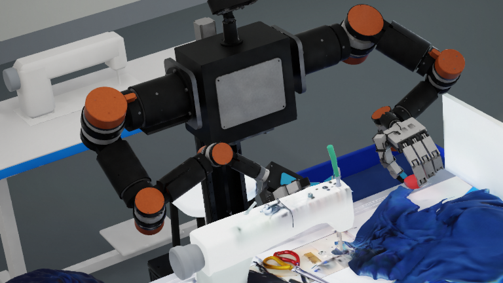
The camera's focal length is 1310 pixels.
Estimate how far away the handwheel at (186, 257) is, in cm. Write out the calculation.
Physical size ≈ 8.0 cm
Opposite edges: (182, 246), (192, 274)
Size in pixels = √((192 - 182)² + (274 - 246)²) = 30 px
Distance = focal length · physical size / size in pixels = 1310 · 8.0 / 30 = 349.3 cm
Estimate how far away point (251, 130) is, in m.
4.043
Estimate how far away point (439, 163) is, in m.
3.824
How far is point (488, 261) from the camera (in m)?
3.598
